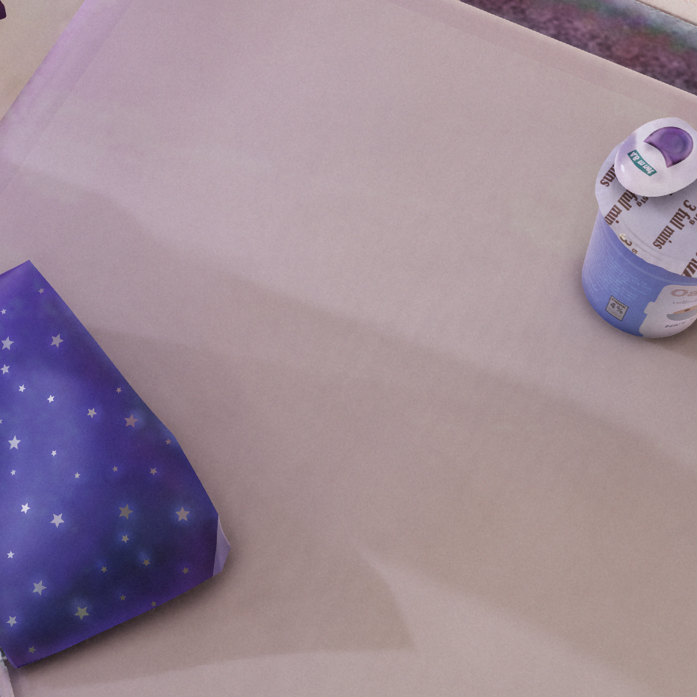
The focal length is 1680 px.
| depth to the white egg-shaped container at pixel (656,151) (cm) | 87.7 |
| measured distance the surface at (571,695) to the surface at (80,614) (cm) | 24.5 |
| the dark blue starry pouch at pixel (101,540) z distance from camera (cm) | 79.6 |
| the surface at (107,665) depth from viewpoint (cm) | 80.8 |
